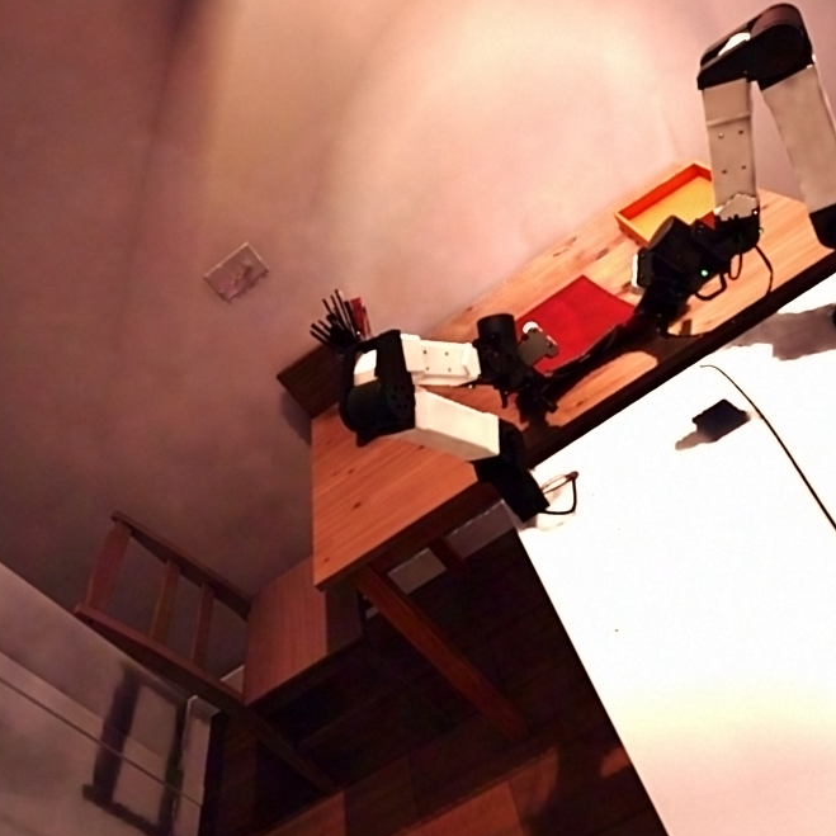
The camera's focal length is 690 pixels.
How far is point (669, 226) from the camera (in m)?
1.049
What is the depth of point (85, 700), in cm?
211.1
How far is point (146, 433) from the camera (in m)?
1.990
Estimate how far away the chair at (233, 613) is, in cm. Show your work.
Physical size ≈ 84.6 cm
Opposite edges: (112, 528), (372, 712)
Size in pixels = √((372 − 112)² + (712 − 528)²) = 319 px
Distance from the camera = focal length × physical size ÷ size in pixels = 690 × 84.6 ÷ 319 = 183.0 cm
